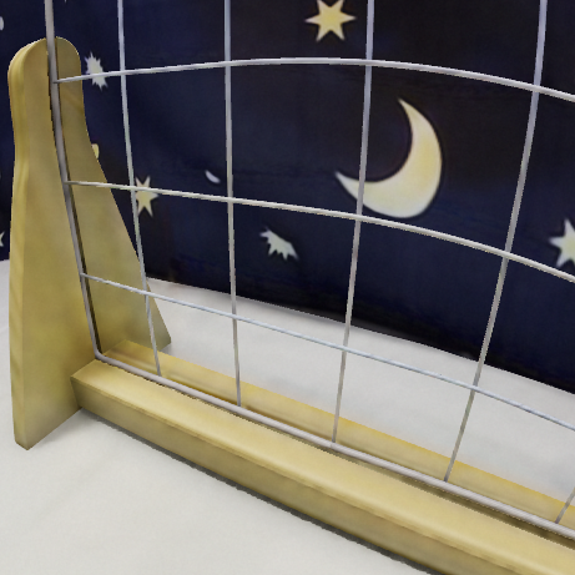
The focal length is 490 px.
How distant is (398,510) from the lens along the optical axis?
0.167 meters

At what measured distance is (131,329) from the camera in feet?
0.938

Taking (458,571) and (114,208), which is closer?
(458,571)

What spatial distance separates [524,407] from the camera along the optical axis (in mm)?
146

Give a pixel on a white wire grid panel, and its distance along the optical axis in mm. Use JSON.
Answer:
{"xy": [364, 458], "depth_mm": 189}

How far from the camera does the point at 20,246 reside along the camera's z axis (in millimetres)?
208

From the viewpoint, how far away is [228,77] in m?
0.163

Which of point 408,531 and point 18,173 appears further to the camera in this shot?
point 18,173

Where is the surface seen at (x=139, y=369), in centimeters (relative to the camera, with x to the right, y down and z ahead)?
(-7.9, 4.2, 24.8)

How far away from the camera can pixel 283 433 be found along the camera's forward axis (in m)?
0.213

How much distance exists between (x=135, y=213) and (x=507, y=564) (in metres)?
0.208

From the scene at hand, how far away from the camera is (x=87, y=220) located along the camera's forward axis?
0.785 ft

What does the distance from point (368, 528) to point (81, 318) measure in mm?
181

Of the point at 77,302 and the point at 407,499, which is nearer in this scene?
the point at 407,499

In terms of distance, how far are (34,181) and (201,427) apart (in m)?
0.140

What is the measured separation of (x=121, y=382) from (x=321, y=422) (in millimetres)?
107

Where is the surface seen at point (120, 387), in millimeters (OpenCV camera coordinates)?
(-86, 49, 237)

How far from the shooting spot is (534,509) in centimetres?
16.7
